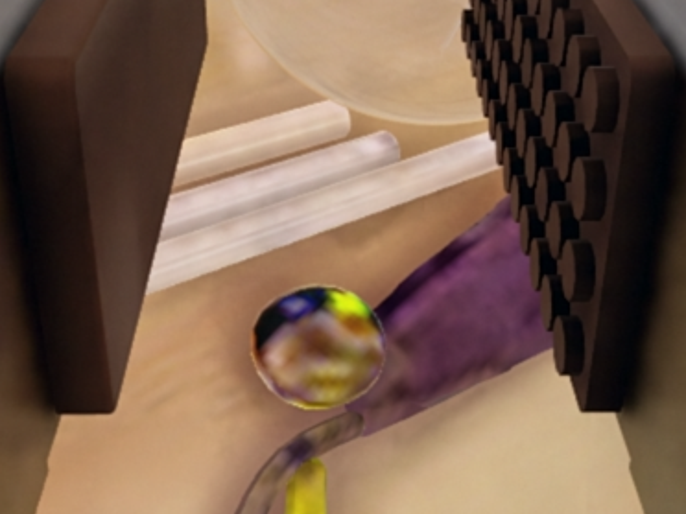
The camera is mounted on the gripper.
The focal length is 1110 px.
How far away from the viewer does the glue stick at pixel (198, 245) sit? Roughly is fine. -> 18cm.
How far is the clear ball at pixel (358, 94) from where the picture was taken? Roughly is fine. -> 17cm.
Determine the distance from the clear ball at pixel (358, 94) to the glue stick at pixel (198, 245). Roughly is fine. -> 4cm.
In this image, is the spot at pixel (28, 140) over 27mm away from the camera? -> Yep.
